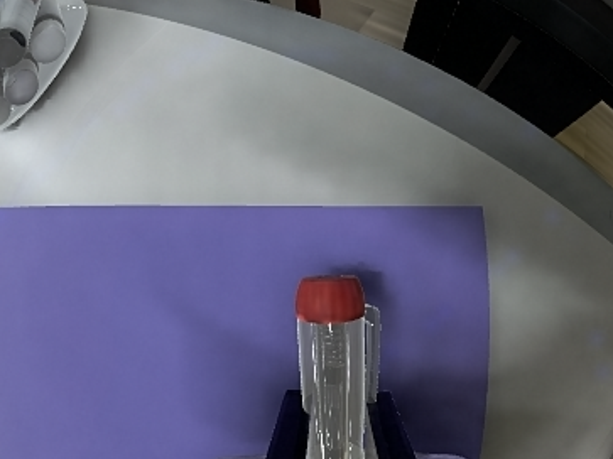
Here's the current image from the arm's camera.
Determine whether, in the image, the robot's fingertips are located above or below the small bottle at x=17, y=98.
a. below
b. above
a

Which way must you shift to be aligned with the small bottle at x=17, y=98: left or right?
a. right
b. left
b

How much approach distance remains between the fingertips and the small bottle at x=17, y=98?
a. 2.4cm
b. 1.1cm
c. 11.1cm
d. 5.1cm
b

